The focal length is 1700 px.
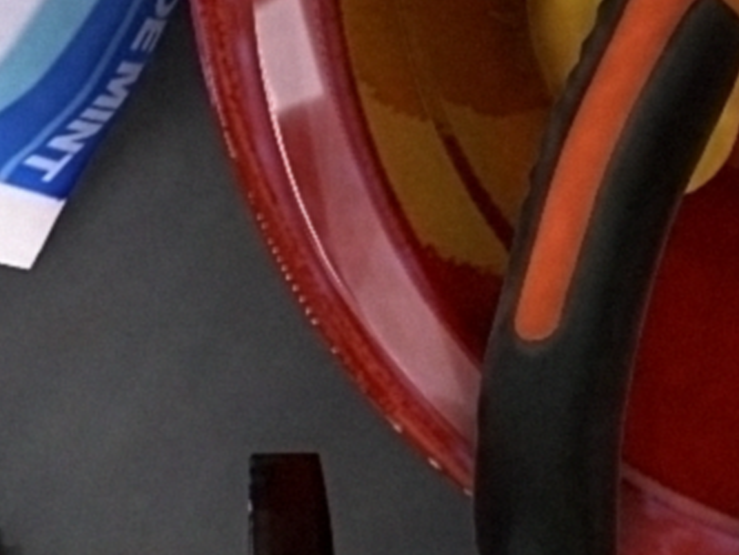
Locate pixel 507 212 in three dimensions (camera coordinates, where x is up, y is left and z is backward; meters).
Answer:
(0.007, -0.016, -0.201)

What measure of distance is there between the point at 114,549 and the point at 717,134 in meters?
0.104

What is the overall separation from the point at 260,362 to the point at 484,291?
57mm

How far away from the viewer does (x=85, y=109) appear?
20.8 centimetres

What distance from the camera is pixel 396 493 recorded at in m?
0.248

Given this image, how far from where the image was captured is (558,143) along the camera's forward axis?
0.175 m

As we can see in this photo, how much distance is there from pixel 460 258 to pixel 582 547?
0.119ft

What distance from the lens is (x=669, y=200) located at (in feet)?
0.587

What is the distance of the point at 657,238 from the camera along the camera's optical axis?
0.589 ft

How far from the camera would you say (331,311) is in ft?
0.601

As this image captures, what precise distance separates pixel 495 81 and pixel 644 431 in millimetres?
45

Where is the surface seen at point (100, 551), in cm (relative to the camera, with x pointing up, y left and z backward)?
(-4.1, 4.0, -24.7)

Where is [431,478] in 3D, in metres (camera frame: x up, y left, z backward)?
(-0.029, -0.009, -0.247)

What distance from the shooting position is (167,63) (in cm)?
22.5

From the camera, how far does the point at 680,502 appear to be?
192 millimetres

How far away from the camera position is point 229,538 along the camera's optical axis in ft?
0.814
